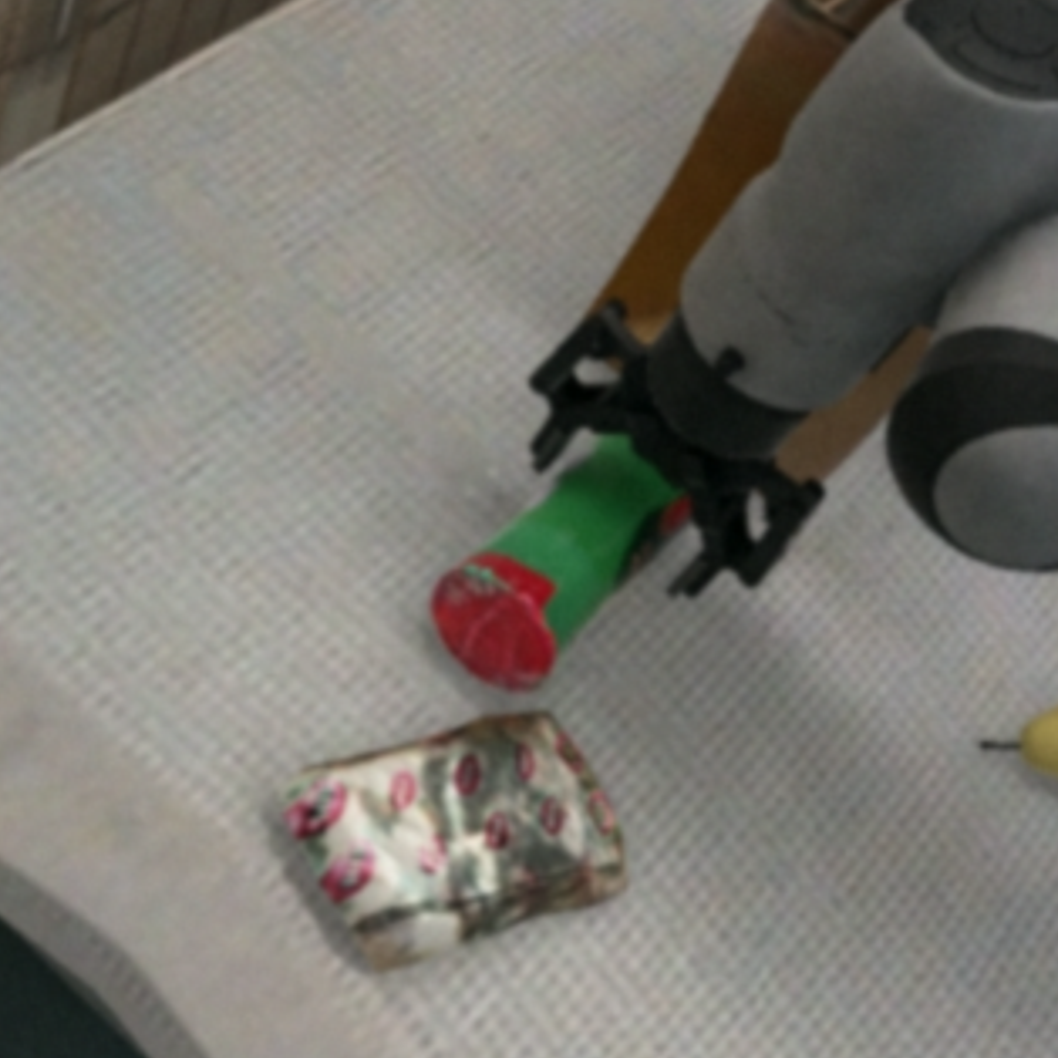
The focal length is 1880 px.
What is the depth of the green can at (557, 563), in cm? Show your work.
Actual span ≈ 6.2 cm
Edges: (512, 521), (606, 609)
Span in the image = √((606 − 512)² + (609 − 521)²) = 129 px
Depth = focal length × actual span ÷ span in the image = 1880 × 6.2 ÷ 129 = 90.4 cm
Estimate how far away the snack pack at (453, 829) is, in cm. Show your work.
Actual span ≈ 9.5 cm
Edges: (423, 738), (489, 936)
Span in the image = √((489 − 423)² + (936 − 738)²) = 209 px
Depth = focal length × actual span ÷ span in the image = 1880 × 9.5 ÷ 209 = 85.5 cm
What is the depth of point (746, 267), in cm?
75.2
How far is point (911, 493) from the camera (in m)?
0.69
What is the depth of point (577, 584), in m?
0.89
